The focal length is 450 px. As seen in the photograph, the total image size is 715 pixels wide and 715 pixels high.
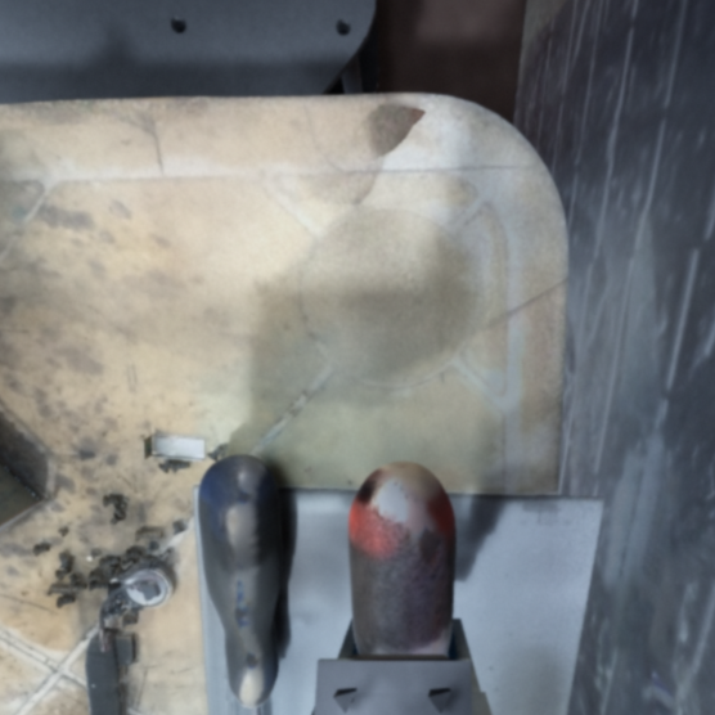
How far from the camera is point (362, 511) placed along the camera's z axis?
134mm

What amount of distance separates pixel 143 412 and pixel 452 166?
0.156 m

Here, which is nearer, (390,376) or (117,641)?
(390,376)

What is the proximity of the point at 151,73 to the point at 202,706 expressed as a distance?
487 mm

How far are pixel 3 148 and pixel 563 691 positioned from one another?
0.330 meters

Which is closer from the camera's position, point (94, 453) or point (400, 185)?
point (400, 185)

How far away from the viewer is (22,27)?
0.463 m

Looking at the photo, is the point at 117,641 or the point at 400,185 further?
the point at 117,641

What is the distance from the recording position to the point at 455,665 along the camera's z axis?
0.071m

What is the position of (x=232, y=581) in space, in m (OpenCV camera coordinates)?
(-0.043, 0.086, 0.166)

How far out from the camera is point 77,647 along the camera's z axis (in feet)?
0.711

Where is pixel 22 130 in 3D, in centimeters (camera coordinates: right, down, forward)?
(-11.1, -7.5, 18.8)

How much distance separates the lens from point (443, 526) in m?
0.129

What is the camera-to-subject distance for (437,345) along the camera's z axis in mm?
182

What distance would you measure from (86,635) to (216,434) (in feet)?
0.395

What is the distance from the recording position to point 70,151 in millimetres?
187

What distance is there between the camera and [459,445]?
0.612ft
